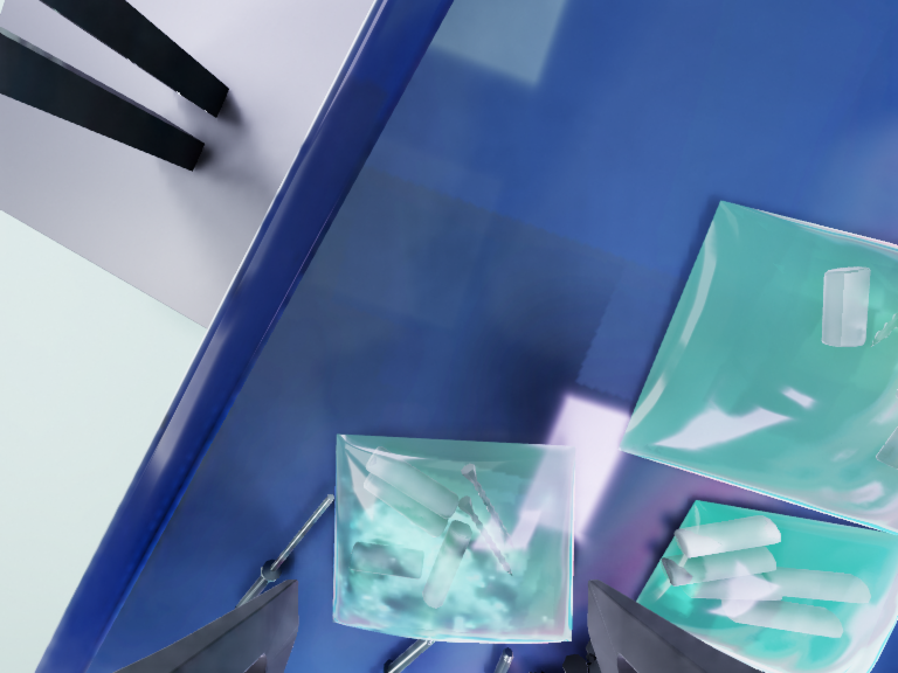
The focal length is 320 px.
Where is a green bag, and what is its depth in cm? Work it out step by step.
Position in the image: (406, 502)
Endpoints: (334, 536), (573, 543)
Size in pixels = √((573 - 334)² + (543 - 536)²) = 239 px
Actual size ≈ 6.1 cm
Distance = focal length · actual size / size in pixels = 320 · 6.1 / 239 = 8.2 cm
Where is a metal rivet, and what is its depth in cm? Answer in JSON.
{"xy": [275, 571], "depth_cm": 8.9}
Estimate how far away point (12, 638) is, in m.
1.021
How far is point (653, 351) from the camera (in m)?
0.080
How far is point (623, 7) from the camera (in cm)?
6.6
